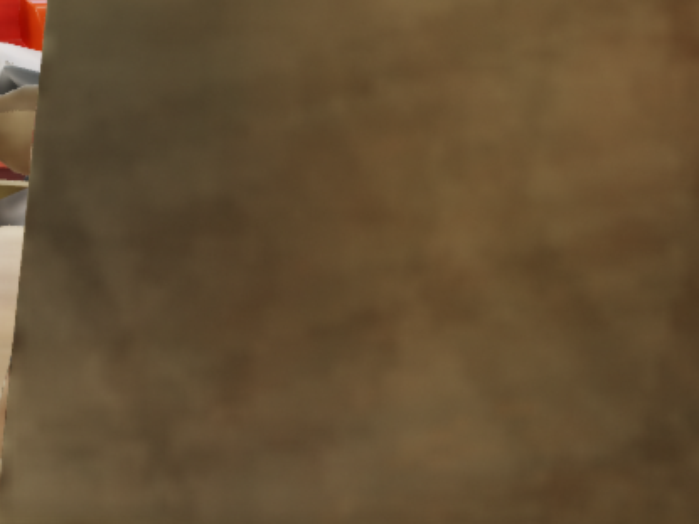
<question>From where this photo was taken, how far away is the wooden box at pixel 642,326 (cm)? Digits only.</question>
<answer>20</answer>
<question>What is the depth value of the spot at 524,507 (cm)? Digits only.</question>
<answer>21</answer>
<question>What's the depth of the spot at 664,283 in this frame (cm)? Digits only.</question>
<answer>20</answer>
<question>How far away from the viewer does the spot at 640,238 sit (cm)? Digits only.</question>
<answer>20</answer>
<question>Distance between the spot at 177,455 and the wooden box at pixel 642,326 please
[cm] Digits only.</question>
<answer>8</answer>
